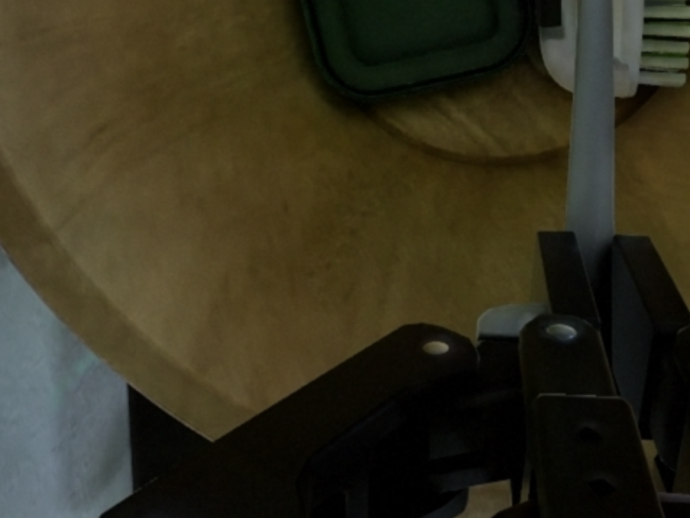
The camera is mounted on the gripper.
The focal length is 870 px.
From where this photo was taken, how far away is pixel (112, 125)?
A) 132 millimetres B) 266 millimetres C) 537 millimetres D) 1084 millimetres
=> B
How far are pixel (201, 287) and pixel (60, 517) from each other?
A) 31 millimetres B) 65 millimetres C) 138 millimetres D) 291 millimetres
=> C
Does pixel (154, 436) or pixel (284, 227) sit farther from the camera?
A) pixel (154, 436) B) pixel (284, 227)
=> A
